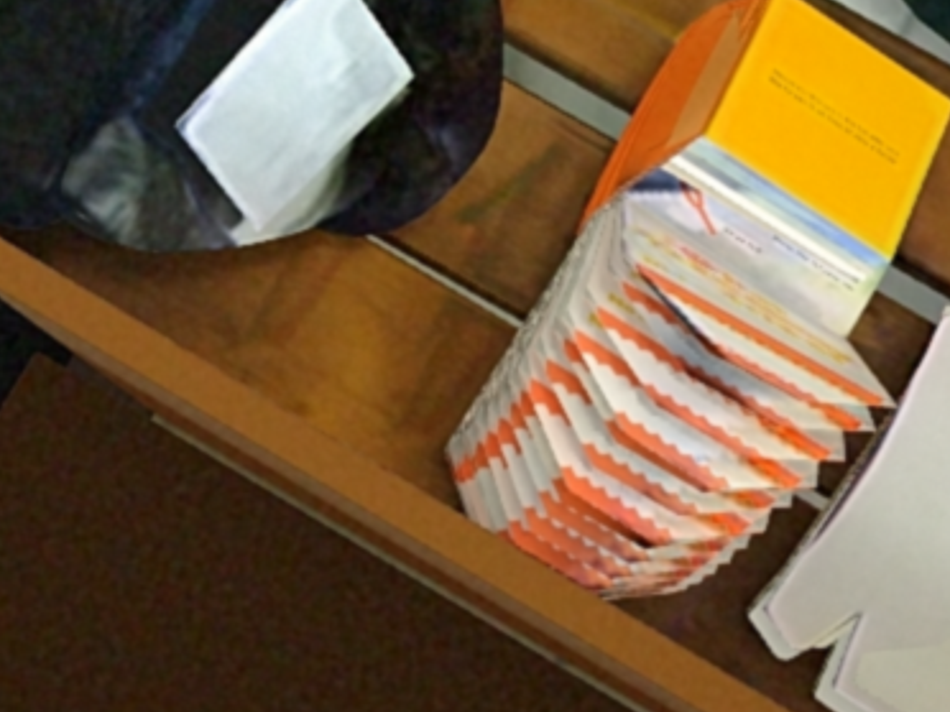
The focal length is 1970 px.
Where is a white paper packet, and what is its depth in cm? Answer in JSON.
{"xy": [284, 123], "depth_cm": 78.0}
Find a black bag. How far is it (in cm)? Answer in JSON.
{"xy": [118, 24], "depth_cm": 76.4}
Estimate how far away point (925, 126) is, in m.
0.81
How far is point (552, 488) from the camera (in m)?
0.75
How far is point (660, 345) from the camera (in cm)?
71.2
